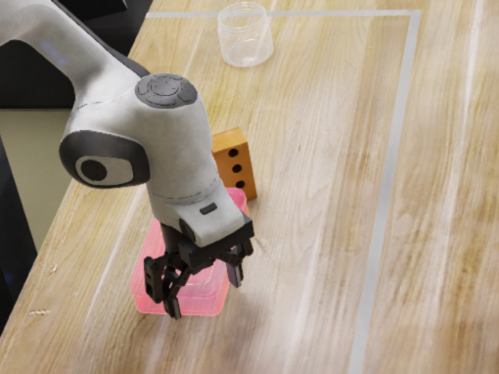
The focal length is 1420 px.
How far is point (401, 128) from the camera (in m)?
2.073
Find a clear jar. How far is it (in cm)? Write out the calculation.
Location: (245, 25)
Edge pixels: (239, 2), (250, 66)
Apparent size = √((250 - 239)² + (66 - 2)²) = 65 px
Real size ≈ 10.7 cm
Depth = focal length × real size / apparent size = 1420 × 10.7 / 65 = 233.8 cm
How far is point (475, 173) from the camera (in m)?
1.968
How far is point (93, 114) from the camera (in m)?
1.652
